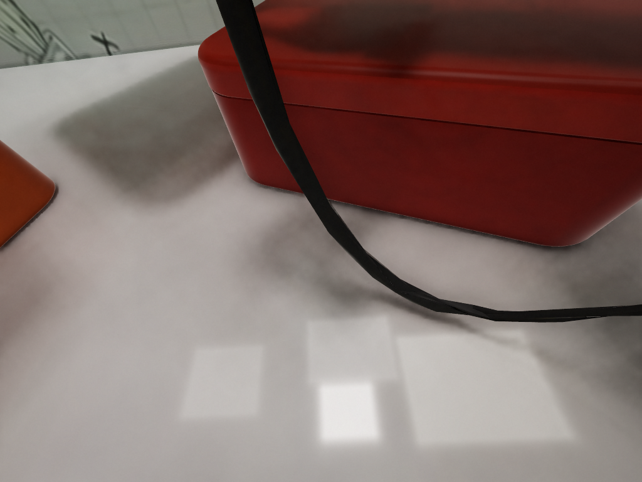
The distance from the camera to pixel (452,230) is 117 mm.
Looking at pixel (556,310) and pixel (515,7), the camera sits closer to pixel (556,310).
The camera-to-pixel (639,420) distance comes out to 74 mm.
